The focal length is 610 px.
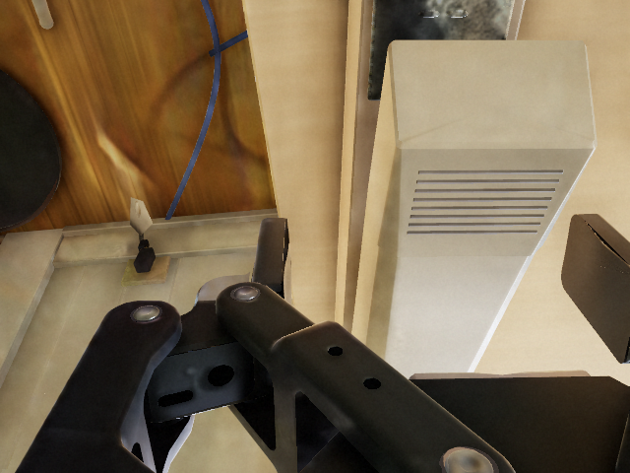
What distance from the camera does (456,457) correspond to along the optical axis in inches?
2.91

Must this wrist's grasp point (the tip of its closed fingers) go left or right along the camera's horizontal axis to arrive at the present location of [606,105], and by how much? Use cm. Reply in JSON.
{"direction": "right", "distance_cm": 4.6}

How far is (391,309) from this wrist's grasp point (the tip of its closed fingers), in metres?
0.05

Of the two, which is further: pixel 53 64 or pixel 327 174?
pixel 53 64

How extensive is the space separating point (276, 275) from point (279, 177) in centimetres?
4.9

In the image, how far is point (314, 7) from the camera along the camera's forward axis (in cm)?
14.2

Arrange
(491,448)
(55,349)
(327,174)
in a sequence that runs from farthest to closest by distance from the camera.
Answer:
(55,349)
(327,174)
(491,448)

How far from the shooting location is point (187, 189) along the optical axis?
108.3cm

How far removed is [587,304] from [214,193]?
974 mm

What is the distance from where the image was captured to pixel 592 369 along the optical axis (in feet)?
0.76

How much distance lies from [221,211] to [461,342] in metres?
0.99

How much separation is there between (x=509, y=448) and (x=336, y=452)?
0.02 metres

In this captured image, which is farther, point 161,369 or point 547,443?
point 161,369

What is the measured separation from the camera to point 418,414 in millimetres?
82

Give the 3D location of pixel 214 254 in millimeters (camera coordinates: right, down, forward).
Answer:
(-174, 31, 1061)

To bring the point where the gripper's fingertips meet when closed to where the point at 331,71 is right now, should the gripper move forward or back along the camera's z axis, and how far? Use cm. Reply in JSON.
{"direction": "back", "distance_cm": 2.0}

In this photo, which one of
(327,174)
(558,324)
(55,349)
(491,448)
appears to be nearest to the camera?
(491,448)

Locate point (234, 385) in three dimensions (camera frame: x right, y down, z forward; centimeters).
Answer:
(-1.6, 2.9, 11.9)

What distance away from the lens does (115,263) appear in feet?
3.51

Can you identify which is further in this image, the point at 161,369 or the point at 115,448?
the point at 161,369

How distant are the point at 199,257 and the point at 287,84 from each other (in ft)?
3.05

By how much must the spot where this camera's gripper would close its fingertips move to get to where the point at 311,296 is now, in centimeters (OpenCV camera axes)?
(-3.1, 2.0, 3.1)

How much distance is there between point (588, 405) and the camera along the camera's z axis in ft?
0.30

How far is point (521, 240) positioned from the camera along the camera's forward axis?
0.11m

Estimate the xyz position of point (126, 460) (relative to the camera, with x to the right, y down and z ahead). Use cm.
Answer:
(-2.5, 2.9, 8.1)

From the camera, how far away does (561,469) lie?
81 millimetres

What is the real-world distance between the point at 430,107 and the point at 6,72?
3.271ft
